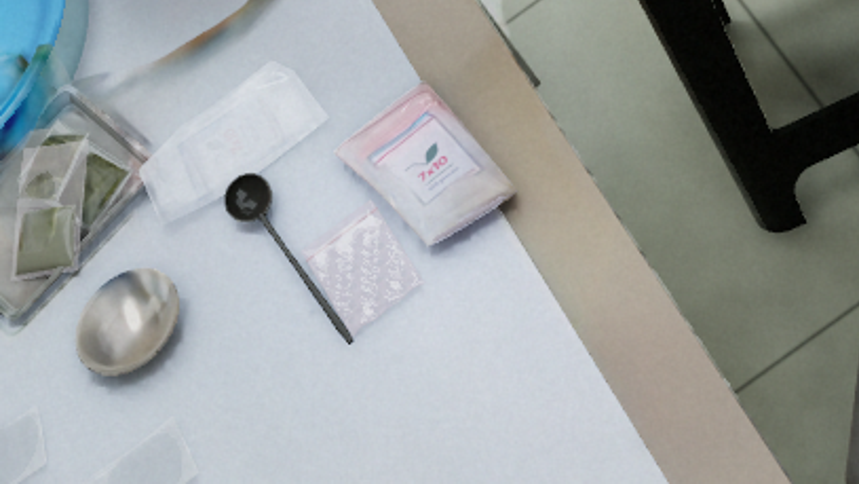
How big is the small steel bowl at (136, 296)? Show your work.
True span: about 9.1 cm
Edges: (84, 364), (170, 278)
Span in the image = sqrt((170 - 84)^2 + (364 - 278)^2) = 122 px
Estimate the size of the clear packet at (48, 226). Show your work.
True span: about 10.4 cm
Edges: (44, 274), (55, 145)
Span in the image = sqrt((55 - 44)^2 + (274 - 145)^2) = 129 px
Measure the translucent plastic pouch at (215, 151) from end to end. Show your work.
True span: about 14.9 cm
Edges: (150, 199), (305, 86)
Span in the image = sqrt((305 - 150)^2 + (199 - 86)^2) = 192 px
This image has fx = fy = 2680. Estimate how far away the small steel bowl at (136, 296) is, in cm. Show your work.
Distance = focal length * true span / span in the image = 2680 * 9.1 / 122 = 199.9 cm
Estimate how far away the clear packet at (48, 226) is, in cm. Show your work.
Distance = focal length * true span / span in the image = 2680 * 10.4 / 129 = 216.1 cm
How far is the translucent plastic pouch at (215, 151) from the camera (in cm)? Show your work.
Distance = focal length * true span / span in the image = 2680 * 14.9 / 192 = 208.0 cm
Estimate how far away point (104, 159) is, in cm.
213.3
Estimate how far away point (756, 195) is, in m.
2.785
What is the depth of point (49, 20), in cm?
220.2
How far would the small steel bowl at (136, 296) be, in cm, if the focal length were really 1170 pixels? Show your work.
Distance = focal length * true span / span in the image = 1170 * 9.1 / 122 = 87.3 cm
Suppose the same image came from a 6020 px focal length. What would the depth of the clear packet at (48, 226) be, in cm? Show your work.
Distance = focal length * true span / span in the image = 6020 * 10.4 / 129 = 485.3 cm
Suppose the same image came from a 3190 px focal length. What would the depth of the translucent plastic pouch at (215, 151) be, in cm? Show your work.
Distance = focal length * true span / span in the image = 3190 * 14.9 / 192 = 247.6 cm
